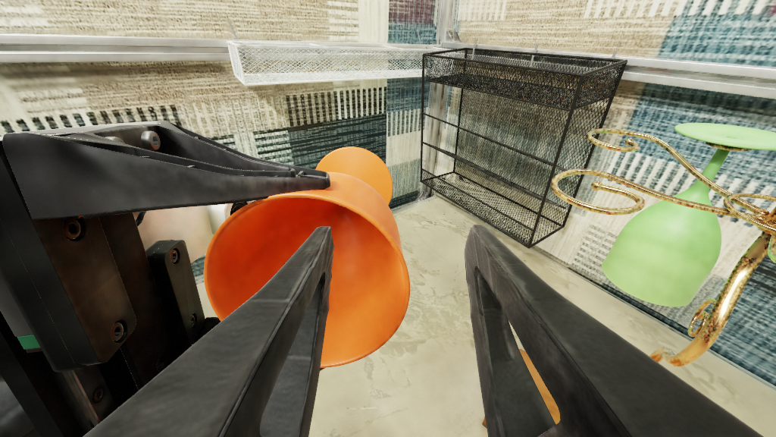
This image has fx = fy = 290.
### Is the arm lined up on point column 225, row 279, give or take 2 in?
No.

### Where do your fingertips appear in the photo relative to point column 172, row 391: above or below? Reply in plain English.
The fingertips appear above point column 172, row 391 in the photo.

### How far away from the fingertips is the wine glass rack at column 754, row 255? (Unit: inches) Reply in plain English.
The distance separating the wine glass rack at column 754, row 255 from the fingertips is 9.8 in.

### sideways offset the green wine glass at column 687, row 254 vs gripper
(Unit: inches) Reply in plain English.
The sideways correction needed to align the end effector with the green wine glass at column 687, row 254 is 10.9 in right.

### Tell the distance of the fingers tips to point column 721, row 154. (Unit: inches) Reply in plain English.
Point column 721, row 154 lies roughly 13.0 in from the fingertips.

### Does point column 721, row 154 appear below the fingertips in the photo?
No.

